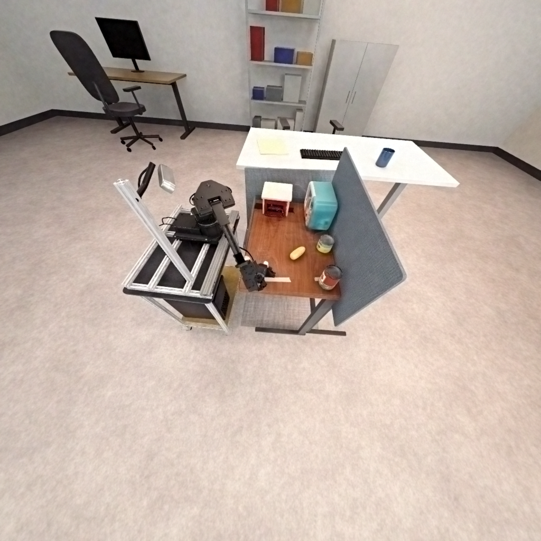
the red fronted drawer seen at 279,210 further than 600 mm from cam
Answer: Yep.
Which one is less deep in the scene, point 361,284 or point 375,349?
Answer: Point 361,284.
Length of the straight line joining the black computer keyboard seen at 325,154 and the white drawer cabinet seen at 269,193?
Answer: About 742 mm.
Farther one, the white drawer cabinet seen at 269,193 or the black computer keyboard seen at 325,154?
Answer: The black computer keyboard.
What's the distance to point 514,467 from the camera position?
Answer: About 855 mm.
